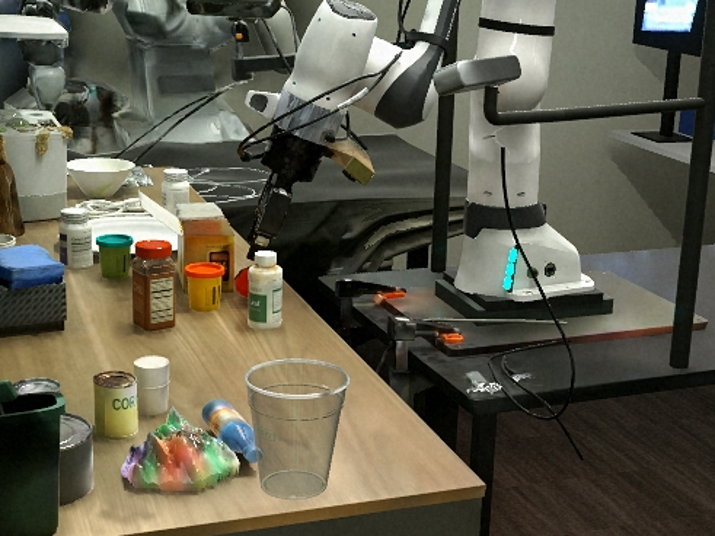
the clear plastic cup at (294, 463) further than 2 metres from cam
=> nope
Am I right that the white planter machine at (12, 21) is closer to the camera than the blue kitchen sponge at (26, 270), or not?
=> nope
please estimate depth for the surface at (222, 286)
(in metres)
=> 1.72
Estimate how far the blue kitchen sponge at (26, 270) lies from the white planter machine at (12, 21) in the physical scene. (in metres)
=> 0.74
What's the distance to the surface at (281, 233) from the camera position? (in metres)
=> 2.70
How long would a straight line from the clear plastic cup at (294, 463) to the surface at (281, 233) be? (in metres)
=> 1.62
